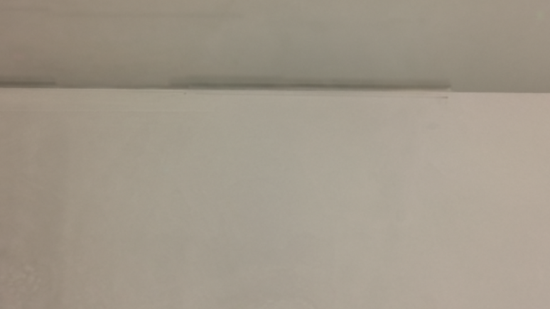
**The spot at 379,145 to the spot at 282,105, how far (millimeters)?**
It comes to 77 mm.

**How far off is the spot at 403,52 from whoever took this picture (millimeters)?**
Around 487 mm.

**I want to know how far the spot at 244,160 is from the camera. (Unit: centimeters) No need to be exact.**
Approximately 44 cm.

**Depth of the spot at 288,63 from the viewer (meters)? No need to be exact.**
0.50 m or so.

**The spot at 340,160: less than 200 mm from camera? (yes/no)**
No.

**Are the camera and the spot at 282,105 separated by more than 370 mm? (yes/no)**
Yes.

